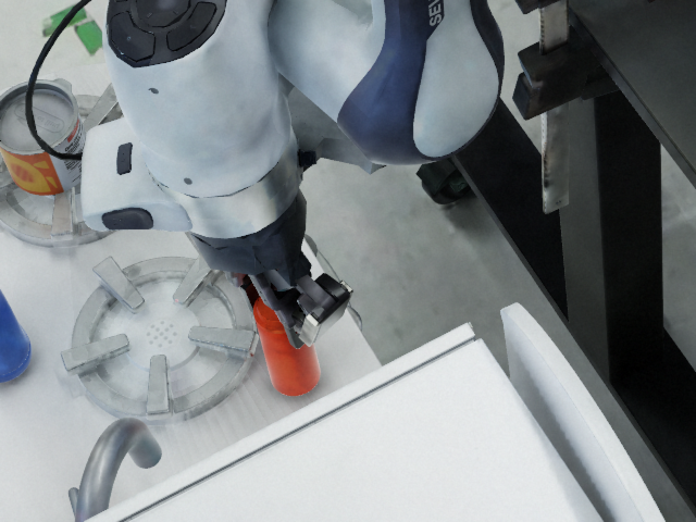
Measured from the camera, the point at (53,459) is 152 cm away.
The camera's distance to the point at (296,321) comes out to 141 cm.
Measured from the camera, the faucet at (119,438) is 133 cm away.
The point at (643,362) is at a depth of 189 cm.
